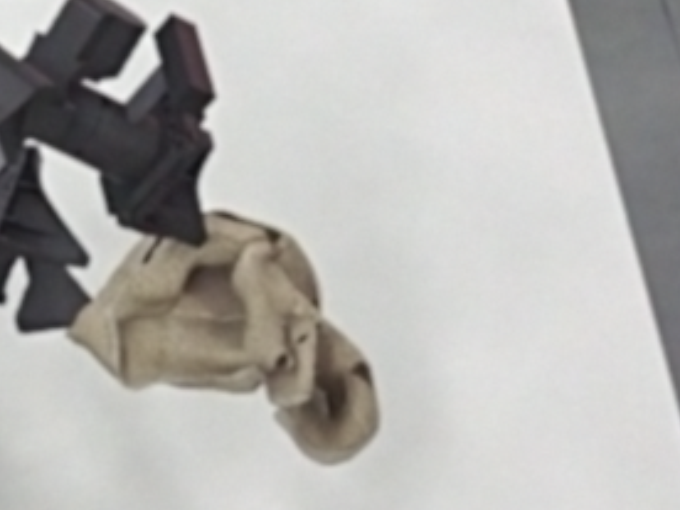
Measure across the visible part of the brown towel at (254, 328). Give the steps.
Real size ≈ 22.9 cm
Edges: (113, 273), (371, 374)
Size in the image = √((371 - 113)² + (374 - 273)²) = 277 px
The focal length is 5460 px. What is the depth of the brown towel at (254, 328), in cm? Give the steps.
Distance = focal length × real size / size in the image = 5460 × 22.9 / 277 = 451.4 cm
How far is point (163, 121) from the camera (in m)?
4.199
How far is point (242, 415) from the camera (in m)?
4.572
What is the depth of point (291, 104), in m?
4.833
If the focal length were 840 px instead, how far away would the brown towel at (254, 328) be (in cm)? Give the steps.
Distance = focal length × real size / size in the image = 840 × 22.9 / 277 = 69.4 cm
